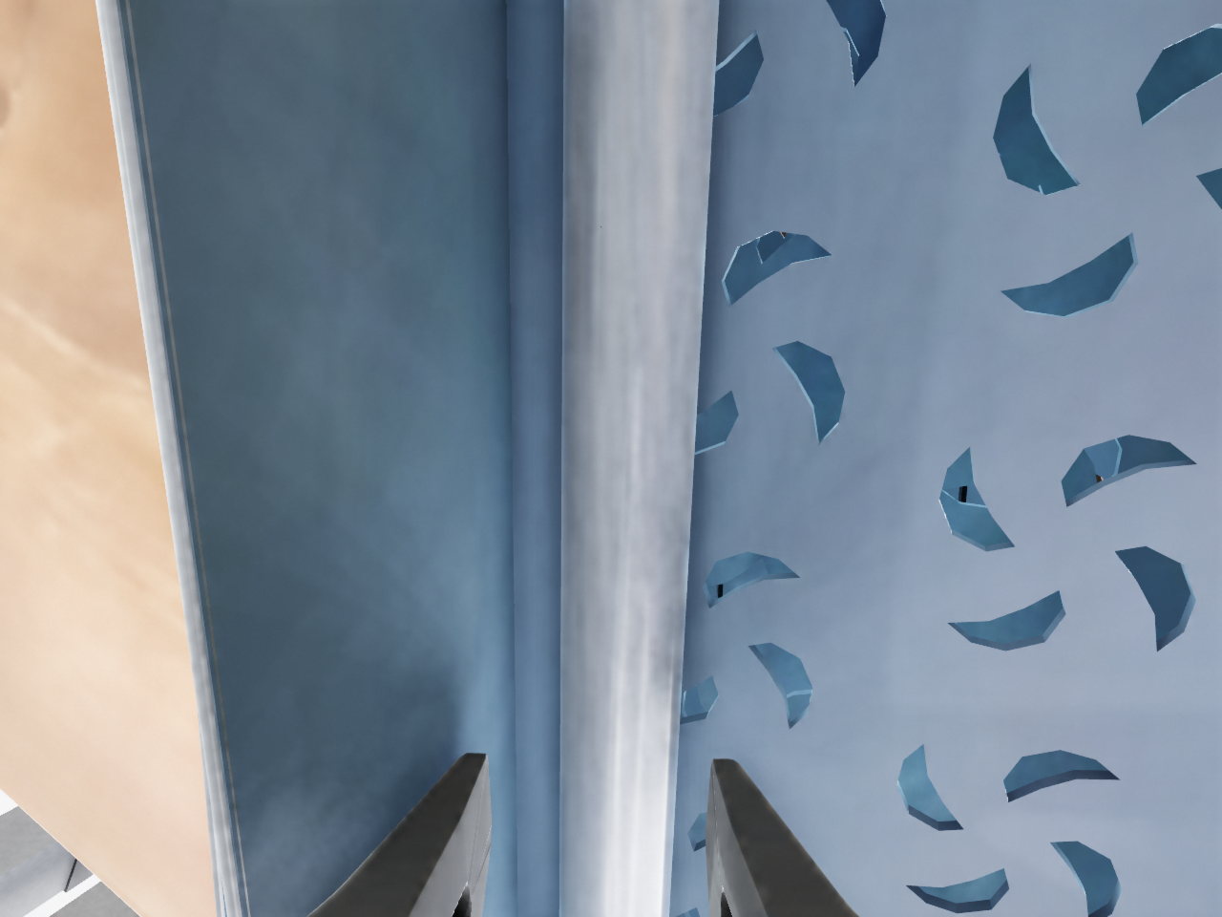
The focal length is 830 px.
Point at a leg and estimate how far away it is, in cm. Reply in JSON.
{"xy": [623, 89], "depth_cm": 8.1}
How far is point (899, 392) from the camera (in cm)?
9.6
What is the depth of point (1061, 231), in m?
0.09
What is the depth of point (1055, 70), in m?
0.08
